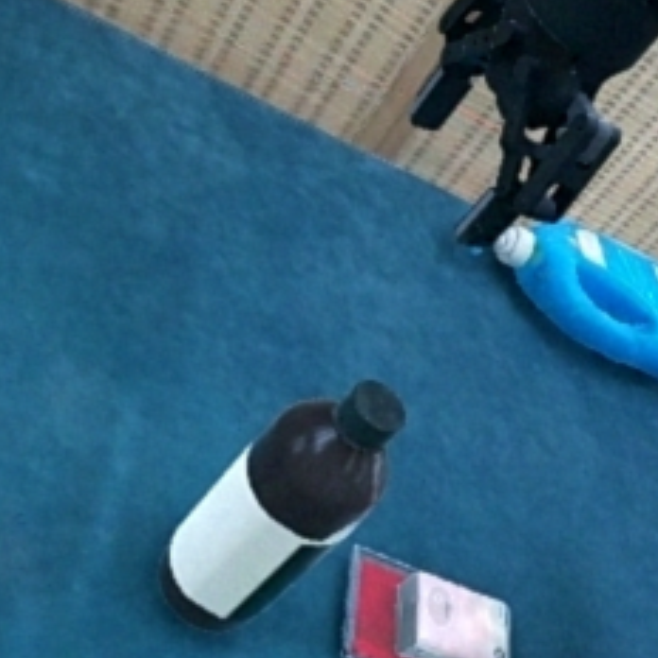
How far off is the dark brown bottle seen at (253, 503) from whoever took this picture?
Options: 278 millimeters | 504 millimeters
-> 504 millimeters
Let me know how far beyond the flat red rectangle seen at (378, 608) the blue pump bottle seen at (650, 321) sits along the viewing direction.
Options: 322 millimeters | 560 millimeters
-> 322 millimeters
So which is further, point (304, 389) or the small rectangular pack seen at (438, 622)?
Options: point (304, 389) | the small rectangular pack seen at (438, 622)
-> point (304, 389)
